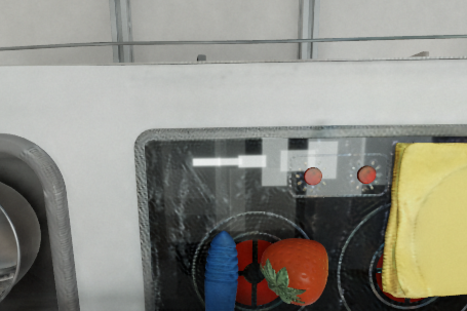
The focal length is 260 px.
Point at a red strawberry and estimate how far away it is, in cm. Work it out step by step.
Location: (305, 279)
Opposite edges: (261, 271), (328, 271)
Span in the image = 328 - 261 = 67 px
Real span ≈ 3.9 cm
Depth = focal length · real span / span in the image = 260 · 3.9 / 67 = 15.1 cm
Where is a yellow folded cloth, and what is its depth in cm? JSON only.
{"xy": [462, 232], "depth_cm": 17.7}
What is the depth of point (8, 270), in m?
0.244
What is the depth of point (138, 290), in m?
0.193
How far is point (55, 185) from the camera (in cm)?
17.4
